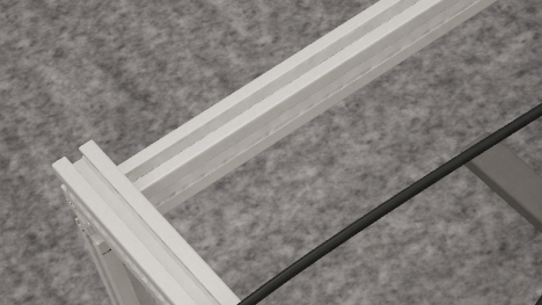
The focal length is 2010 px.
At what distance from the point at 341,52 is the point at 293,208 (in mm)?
750

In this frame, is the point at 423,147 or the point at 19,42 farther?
the point at 19,42

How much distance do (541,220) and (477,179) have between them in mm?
83

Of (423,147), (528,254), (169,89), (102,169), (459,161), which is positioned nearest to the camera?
(459,161)

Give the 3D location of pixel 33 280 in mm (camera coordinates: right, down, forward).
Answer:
(-190, 102, 1601)

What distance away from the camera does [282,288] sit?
1539 millimetres

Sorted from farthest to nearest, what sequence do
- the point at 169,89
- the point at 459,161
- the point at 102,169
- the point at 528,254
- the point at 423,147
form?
1. the point at 169,89
2. the point at 423,147
3. the point at 528,254
4. the point at 102,169
5. the point at 459,161

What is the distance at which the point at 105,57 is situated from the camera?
1762mm

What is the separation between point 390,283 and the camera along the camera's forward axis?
4.984ft

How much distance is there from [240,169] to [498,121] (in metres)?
0.213

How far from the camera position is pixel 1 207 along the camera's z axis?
166.5 cm

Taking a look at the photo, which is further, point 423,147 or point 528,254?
point 423,147

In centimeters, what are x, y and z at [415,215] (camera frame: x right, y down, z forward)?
(11.2, 4.9, 156.0)

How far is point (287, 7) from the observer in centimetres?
175.5

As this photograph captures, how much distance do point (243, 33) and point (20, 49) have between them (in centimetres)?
20.6

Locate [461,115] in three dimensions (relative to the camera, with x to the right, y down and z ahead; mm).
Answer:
(154, -30, 1622)

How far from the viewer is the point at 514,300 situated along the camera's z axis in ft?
4.863

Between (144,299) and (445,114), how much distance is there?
0.793m

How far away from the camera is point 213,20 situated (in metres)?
1.765

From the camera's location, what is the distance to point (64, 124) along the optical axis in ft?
5.629

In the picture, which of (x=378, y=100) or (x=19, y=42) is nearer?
(x=378, y=100)

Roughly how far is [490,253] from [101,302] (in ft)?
1.004

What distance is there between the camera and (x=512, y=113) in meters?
1.612
